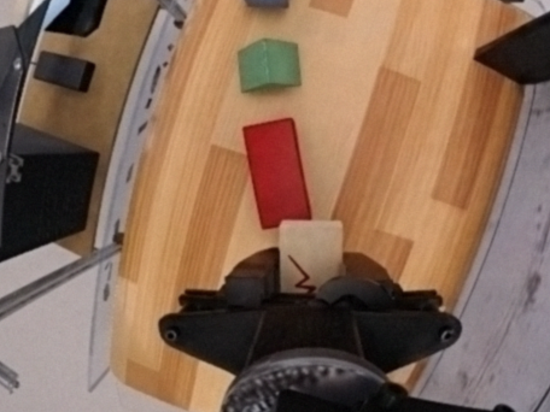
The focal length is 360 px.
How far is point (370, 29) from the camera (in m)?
0.222
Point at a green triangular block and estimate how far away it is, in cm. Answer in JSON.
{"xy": [271, 60], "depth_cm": 20.7}
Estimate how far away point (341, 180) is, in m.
0.233
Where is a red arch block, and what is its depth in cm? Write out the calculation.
Position in the image: (276, 146)
Endpoints: (252, 178), (302, 168)
Size in the image = sqrt((302 - 252)^2 + (178 - 168)^2) = 51 px
Real size ≈ 2.9 cm
Distance from the camera = focal length * real size / size in the image = 360 * 2.9 / 51 = 20.5 cm
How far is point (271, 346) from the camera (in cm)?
8.2
